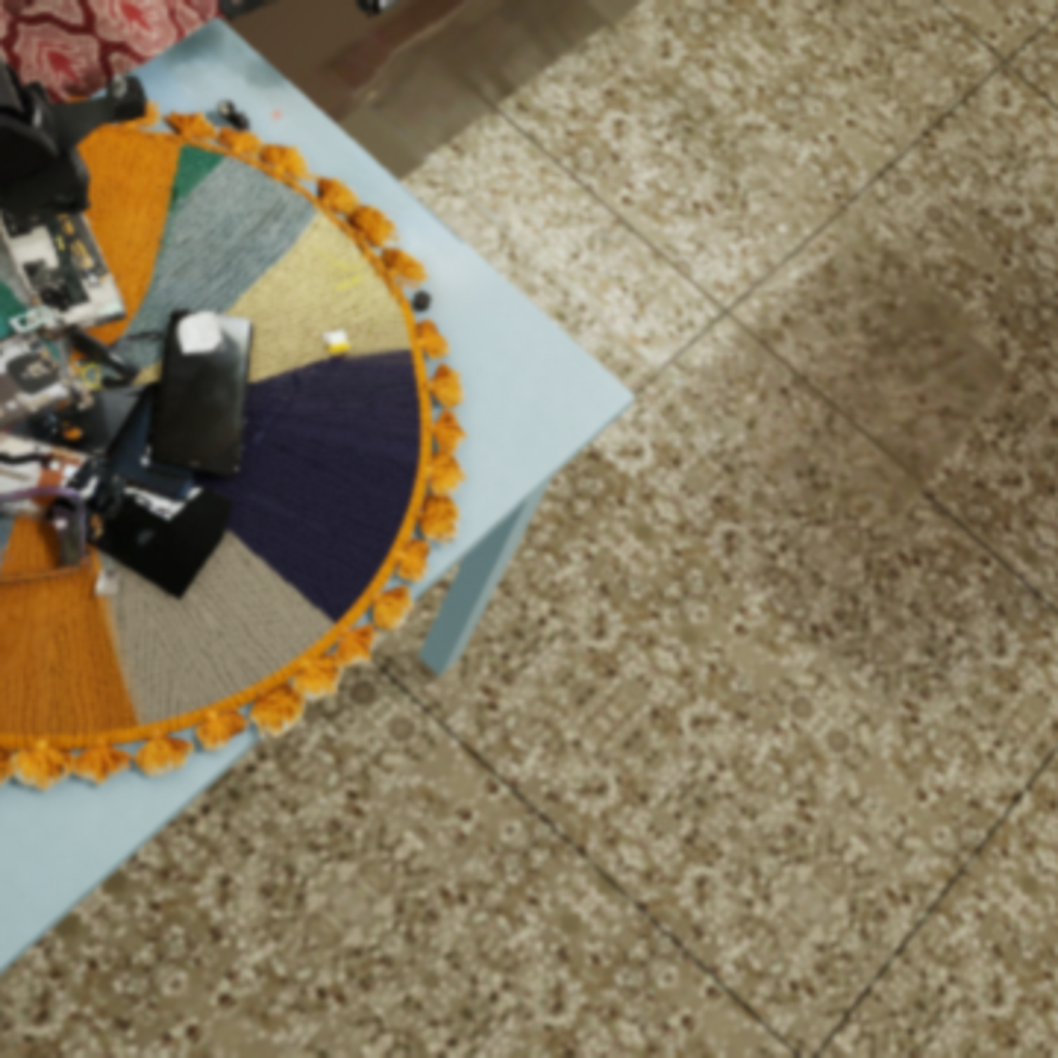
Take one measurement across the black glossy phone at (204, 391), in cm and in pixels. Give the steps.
Real size ≈ 7.2 cm
Edges: (158, 384), (246, 399)
Size in the image = √((246 − 158)² + (399 − 384)²) = 89 px
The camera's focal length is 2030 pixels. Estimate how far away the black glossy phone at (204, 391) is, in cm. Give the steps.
Distance = focal length × real size ÷ size in the image = 2030 × 7.2 ÷ 89 = 164.2 cm
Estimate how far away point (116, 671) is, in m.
1.589
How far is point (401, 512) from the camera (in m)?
1.730
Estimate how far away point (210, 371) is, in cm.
171.8
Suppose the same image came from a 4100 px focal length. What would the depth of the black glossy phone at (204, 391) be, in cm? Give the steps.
Distance = focal length × real size ÷ size in the image = 4100 × 7.2 ÷ 89 = 331.7 cm
